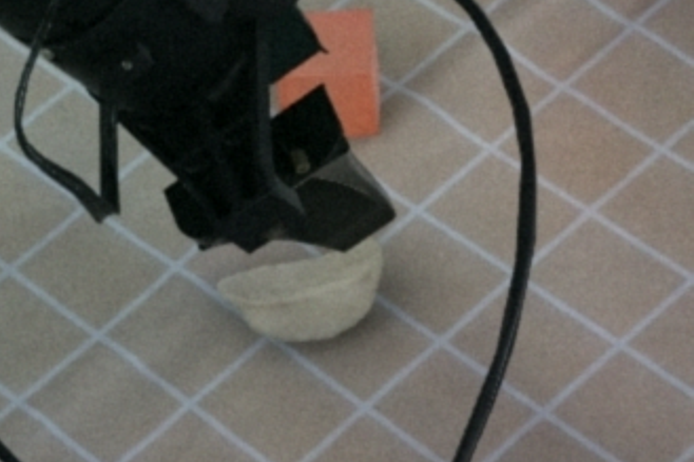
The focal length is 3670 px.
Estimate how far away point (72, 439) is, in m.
1.279
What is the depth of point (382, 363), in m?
1.281
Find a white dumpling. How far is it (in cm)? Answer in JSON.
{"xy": [349, 290], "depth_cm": 127.7}
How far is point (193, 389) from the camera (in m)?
1.286
